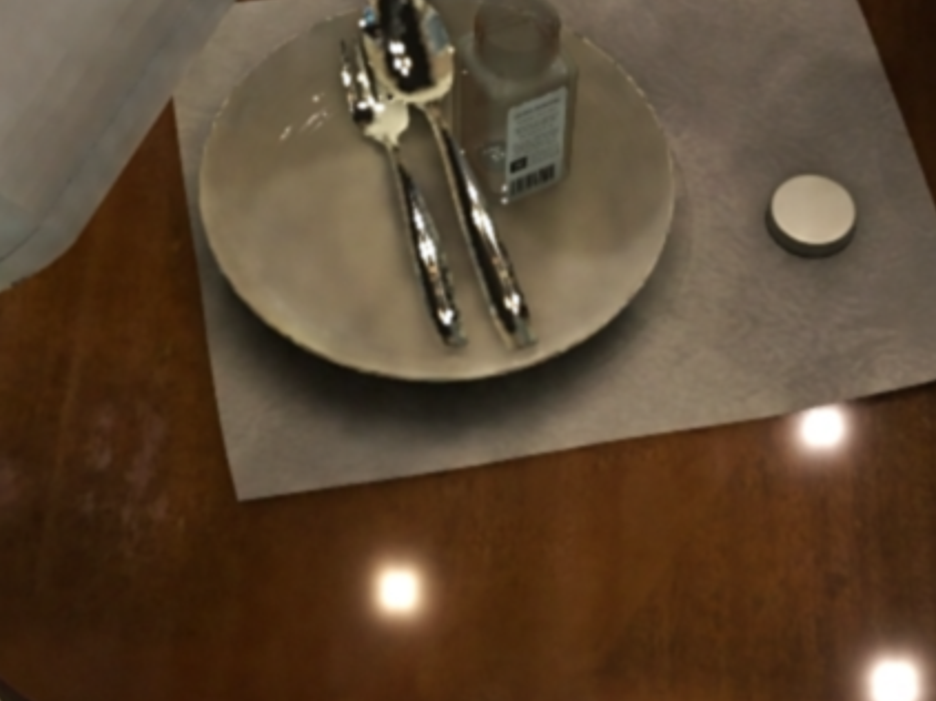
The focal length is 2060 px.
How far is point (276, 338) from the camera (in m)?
0.933
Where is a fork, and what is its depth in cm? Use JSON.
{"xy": [429, 262], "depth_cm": 94.2}
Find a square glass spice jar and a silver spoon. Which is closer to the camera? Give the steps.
Square glass spice jar: at (493, 107), depth ≈ 90.5 cm
Silver spoon: at (422, 49), depth ≈ 100.7 cm
Compare the depths: 90.5 < 100.7
Closer to the camera: square glass spice jar
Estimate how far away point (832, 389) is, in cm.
93.5
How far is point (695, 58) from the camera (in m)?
1.038
